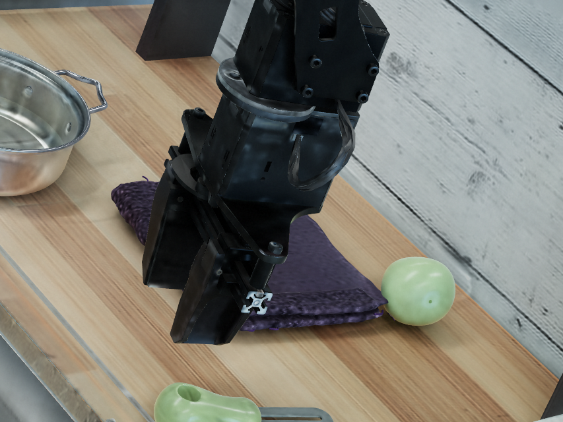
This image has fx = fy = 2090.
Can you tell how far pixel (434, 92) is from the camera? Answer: ~40.4 inches
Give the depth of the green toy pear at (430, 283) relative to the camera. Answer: ~37.8 inches
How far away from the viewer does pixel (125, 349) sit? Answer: ~35.0 inches
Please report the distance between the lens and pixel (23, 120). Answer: ~40.2 inches
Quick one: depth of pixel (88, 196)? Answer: ~38.8 inches
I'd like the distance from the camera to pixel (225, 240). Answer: ~31.2 inches
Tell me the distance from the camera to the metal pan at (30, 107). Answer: ~40.2 inches
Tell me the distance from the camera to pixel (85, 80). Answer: ~40.3 inches
